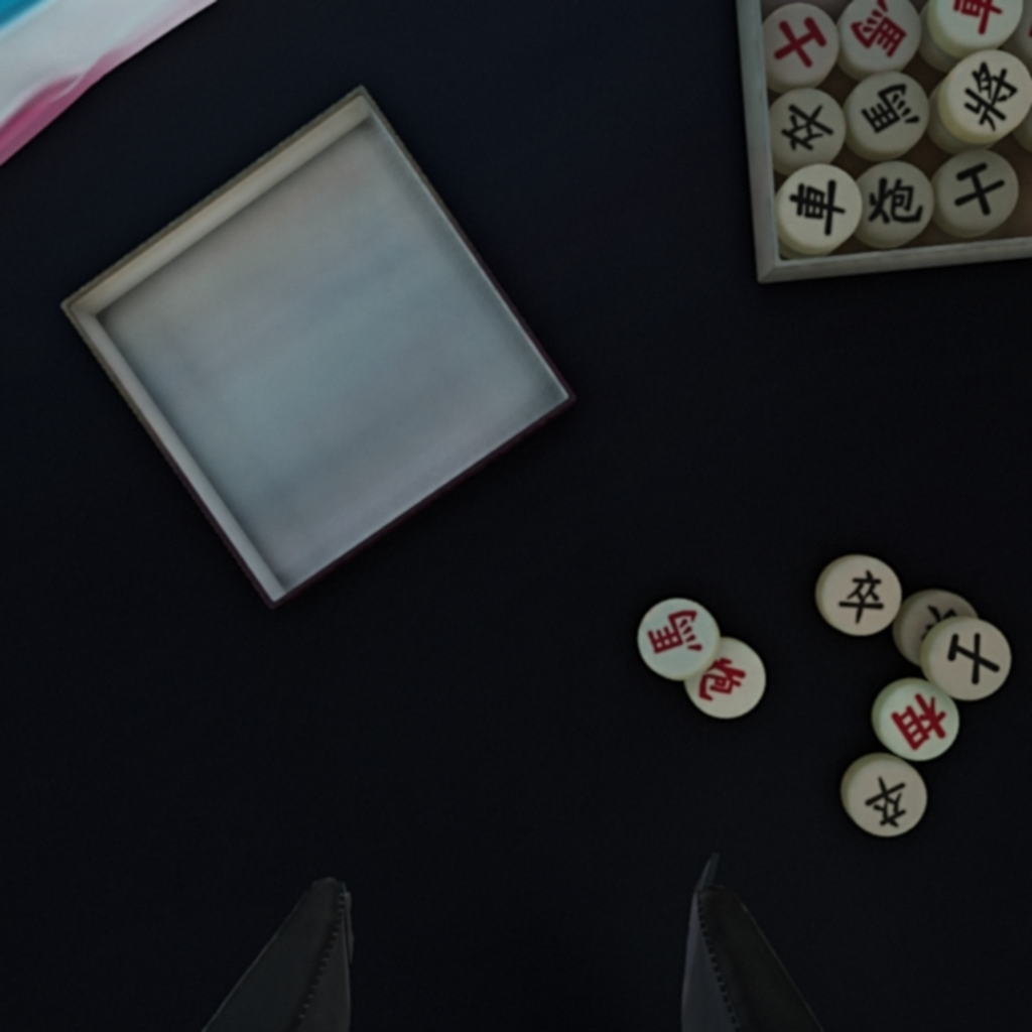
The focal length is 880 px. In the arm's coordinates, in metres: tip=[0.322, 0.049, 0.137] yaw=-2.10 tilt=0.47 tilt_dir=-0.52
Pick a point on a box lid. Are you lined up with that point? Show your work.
Box lid: at (327, 252)
Going straight down, the gripper lands at: (541, 620)
Error right in the image ≈ -0.079 m
Error up in the image ≈ 0.124 m
Image right, in the arm's axes = (cos(yaw), sin(yaw)) = (cos(-2.10), sin(-2.10)) = (-0.505, -0.863)
Image up, in the arm's axes = (-sin(yaw), cos(yaw)) = (0.863, -0.505)
Move = error right × image right + error up × image up = -0.079 × (-0.505, -0.863) + 0.124 × (0.863, -0.505) = (0.147, 0.006) m
Target = tip + move = (0.322, 0.049) + (0.147, 0.006) = (0.469, 0.055) m
Distance to move = √(0.147² + 0.006²) = 0.147 m
Lined up (within 0.02 m)? 0.147 ≥ 0.02, so no
